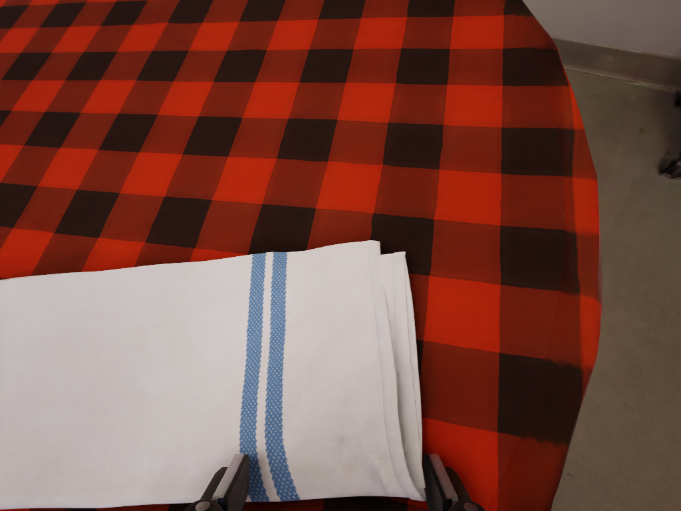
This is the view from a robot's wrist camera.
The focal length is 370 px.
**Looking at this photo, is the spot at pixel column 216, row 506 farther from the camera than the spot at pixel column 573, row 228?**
no

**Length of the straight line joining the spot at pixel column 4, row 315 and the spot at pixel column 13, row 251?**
61 mm

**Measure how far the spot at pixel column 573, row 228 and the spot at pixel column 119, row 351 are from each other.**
293 mm

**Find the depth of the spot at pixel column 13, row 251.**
285 mm

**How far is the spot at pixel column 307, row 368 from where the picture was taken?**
206 mm

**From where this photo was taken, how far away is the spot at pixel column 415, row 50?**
311 mm

